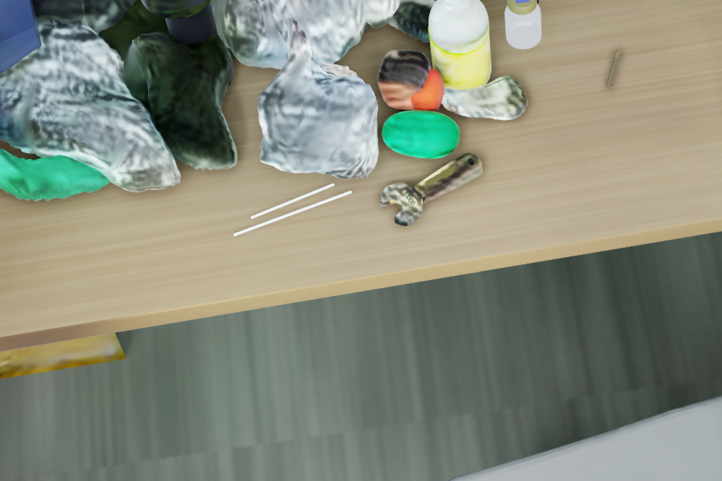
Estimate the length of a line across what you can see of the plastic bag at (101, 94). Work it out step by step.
Actual span ≈ 13.7 cm
Edge pixels: (77, 160), (117, 53)
Apparent span = √((117 - 77)² + (160 - 53)²) = 114 px
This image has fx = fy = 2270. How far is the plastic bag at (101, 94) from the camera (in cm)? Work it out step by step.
Distance = focal length · actual span / apparent span = 2270 · 13.7 / 114 = 272.8 cm
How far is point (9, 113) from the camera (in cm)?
260.0
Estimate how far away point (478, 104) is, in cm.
260.9
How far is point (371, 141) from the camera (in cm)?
250.8
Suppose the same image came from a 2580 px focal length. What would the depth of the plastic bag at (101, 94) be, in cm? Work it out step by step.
Distance = focal length · actual span / apparent span = 2580 · 13.7 / 114 = 310.1 cm
